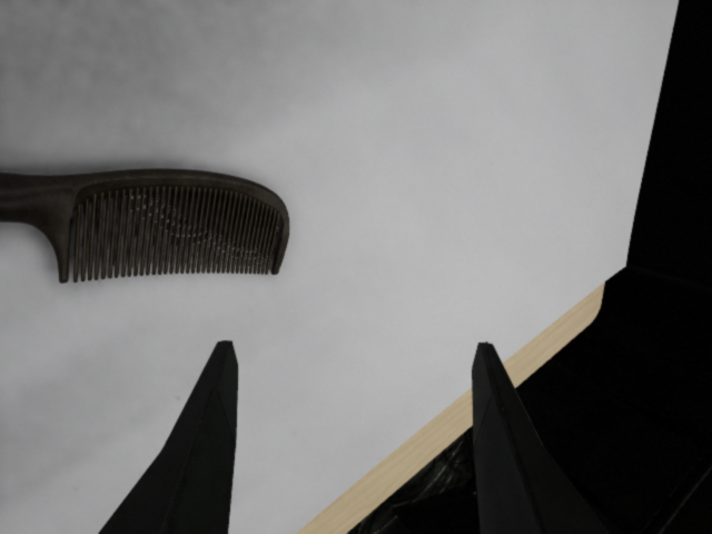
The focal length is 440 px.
* **TCP advance needed to reach the dark comb at column 213, row 198:** 11.0 cm
* **the dark comb at column 213, row 198 horizontal offset from tool tip:** left by 6.8 cm
* **distance, fingertips to pixel column 361, row 98:** 17.7 cm
* **end effector to pixel column 317, row 531 axial:** 8.2 cm
* **pixel column 317, row 531 horizontal side vs hand:** left
* **pixel column 174, row 8 L/R of the jaws:** left
